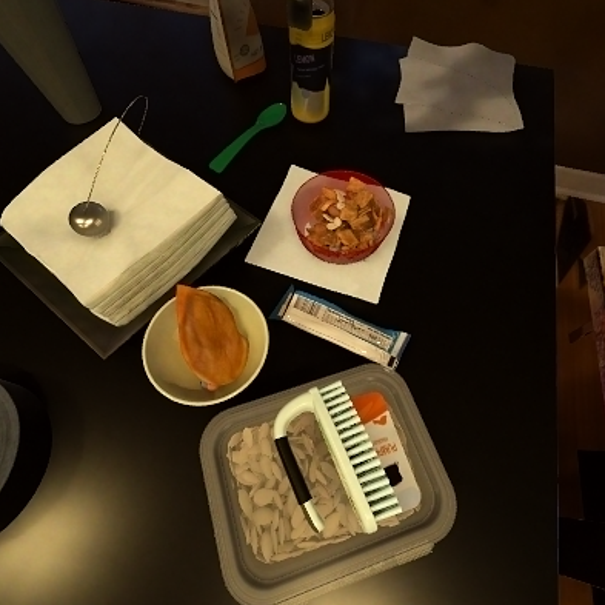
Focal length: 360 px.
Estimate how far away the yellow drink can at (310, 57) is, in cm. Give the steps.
True span ≈ 5.4 cm
Edge pixels: (289, 57), (332, 59)
Apparent span = √((332 - 289)² + (59 - 57)²) = 43 px
Depth = focal length · true span / apparent span = 360 · 5.4 / 43 = 45.2 cm
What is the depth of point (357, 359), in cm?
39.0
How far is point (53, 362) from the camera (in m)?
0.390
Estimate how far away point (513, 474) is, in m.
0.342
